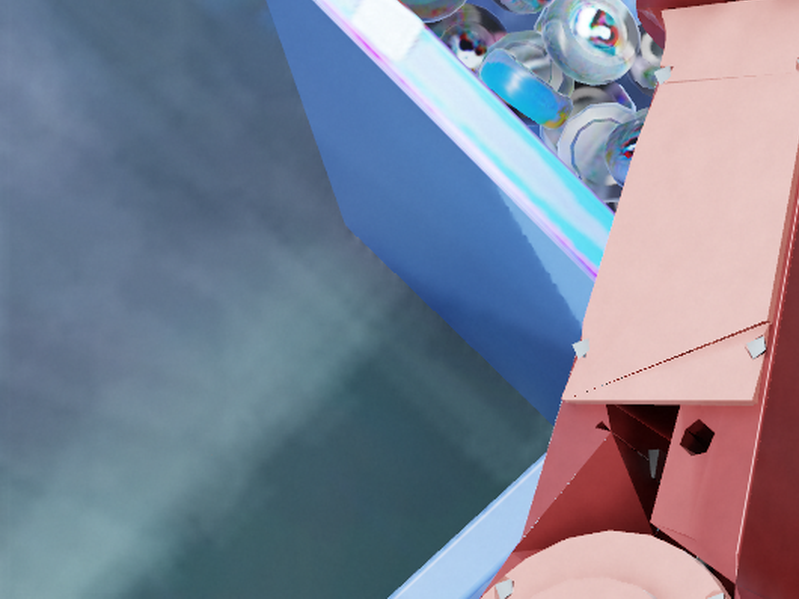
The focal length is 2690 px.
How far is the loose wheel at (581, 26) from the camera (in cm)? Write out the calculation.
Actual size ≈ 3.4 cm
Edge pixels: (555, 0), (627, 71)
Apparent size = √((627 - 555)² + (71 - 0)²) = 101 px
Depth = focal length × actual size / apparent size = 2690 × 3.4 / 101 = 90.6 cm
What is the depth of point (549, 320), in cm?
114.3
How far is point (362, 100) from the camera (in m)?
1.075
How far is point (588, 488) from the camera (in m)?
0.422
